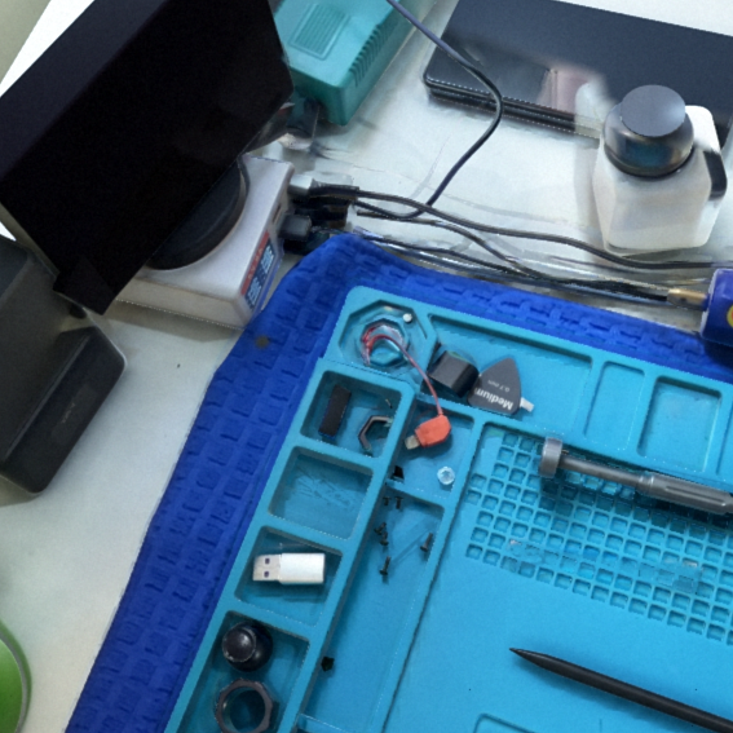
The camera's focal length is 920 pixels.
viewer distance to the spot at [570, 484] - 41.8 cm
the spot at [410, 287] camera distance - 47.0 cm
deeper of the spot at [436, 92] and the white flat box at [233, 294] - the spot at [436, 92]
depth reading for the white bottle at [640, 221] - 43.8 cm
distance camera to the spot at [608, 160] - 42.7 cm
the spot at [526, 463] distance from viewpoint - 42.6 cm
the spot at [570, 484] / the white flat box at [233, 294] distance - 18.3 cm
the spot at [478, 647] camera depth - 39.4 cm
